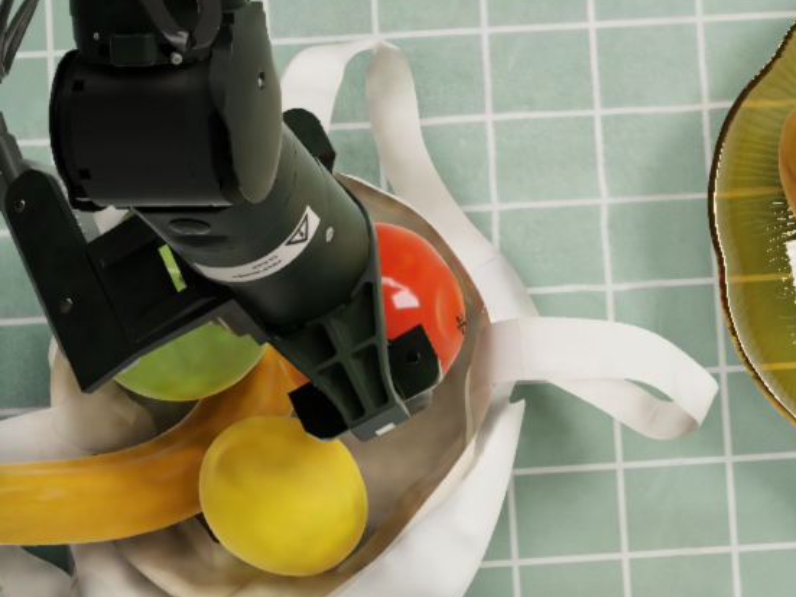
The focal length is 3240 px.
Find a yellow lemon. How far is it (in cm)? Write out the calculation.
Location: (260, 477)
Edge pixels: (204, 456), (361, 535)
Apparent size = √((361 − 204)² + (535 − 456)²) = 176 px
Actual size ≈ 7.2 cm
Distance = focal length × actual size / apparent size = 3240 × 7.2 / 176 = 132.5 cm
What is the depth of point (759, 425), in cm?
139.5
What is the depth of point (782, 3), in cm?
142.1
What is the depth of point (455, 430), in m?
1.386
